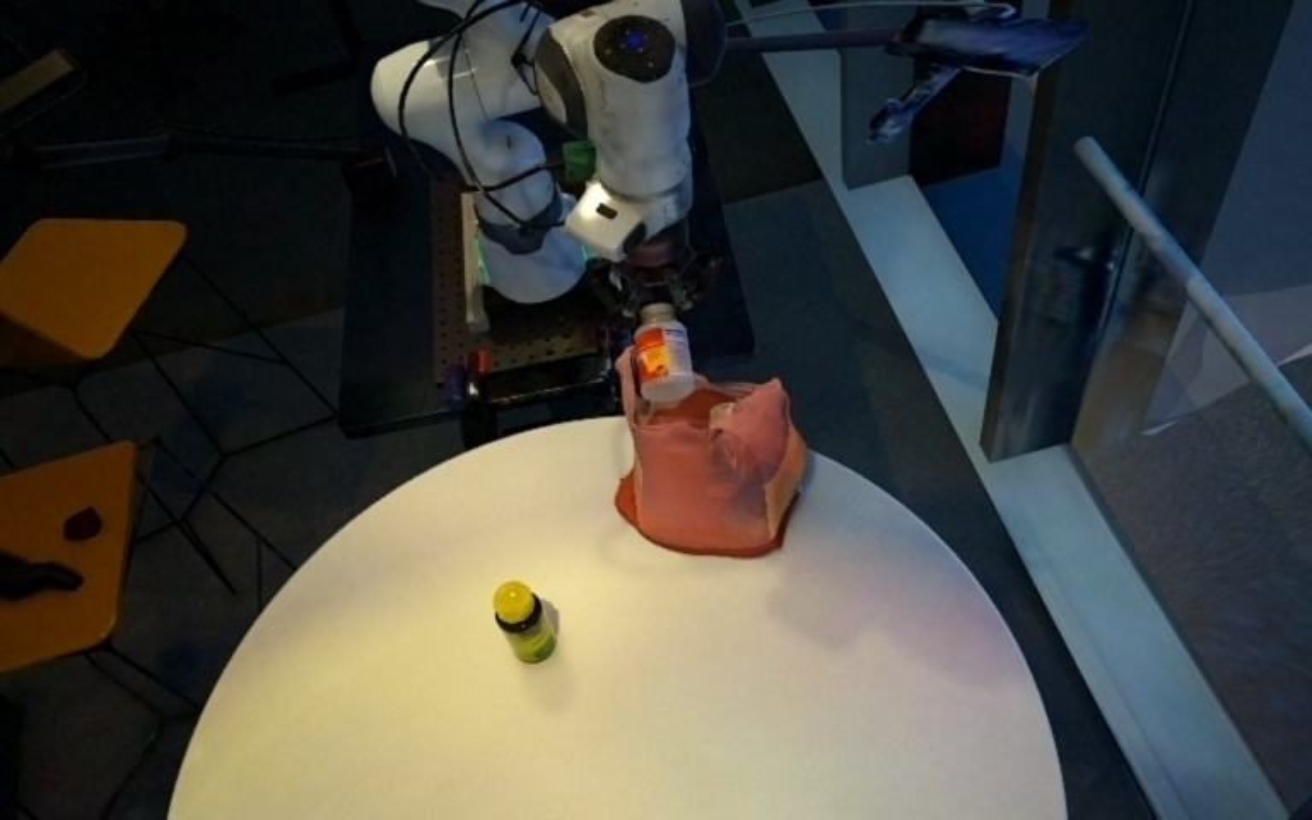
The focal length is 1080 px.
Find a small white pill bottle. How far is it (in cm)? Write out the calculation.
Position in the image: (670, 342)
Edge pixels: (657, 314), (669, 401)
Apparent size = √((669 - 657)² + (401 - 314)²) = 88 px
Physical size ≈ 9.3 cm
Distance from the camera = focal length · physical size / apparent size = 1080 · 9.3 / 88 = 114.1 cm
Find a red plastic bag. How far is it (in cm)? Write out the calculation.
Position in the image: (680, 482)
Edge pixels: (634, 443), (801, 481)
Apparent size = √((801 - 634)² + (481 - 443)²) = 171 px
Physical size ≈ 19.4 cm
Distance from the camera = focal length · physical size / apparent size = 1080 · 19.4 / 171 = 122.5 cm
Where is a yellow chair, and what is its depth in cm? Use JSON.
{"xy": [28, 513], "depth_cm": 187.6}
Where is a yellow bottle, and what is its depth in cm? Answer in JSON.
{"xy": [532, 636], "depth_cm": 113.1}
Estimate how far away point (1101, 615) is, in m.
2.21
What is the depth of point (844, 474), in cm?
127.3
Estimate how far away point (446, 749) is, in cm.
113.5
